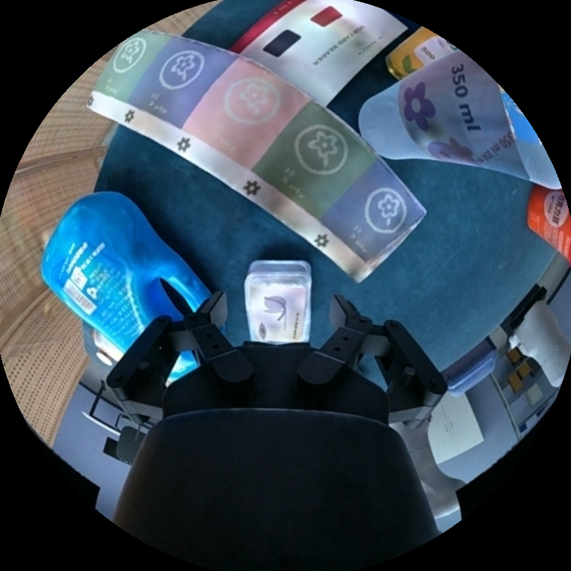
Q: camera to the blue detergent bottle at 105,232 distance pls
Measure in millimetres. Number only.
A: 105
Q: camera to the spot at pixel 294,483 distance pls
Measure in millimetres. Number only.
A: 17
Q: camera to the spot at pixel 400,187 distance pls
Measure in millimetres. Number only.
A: 104
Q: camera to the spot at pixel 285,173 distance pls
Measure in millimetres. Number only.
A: 104
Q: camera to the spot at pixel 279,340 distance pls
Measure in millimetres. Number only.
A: 210
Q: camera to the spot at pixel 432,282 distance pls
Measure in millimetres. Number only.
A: 206
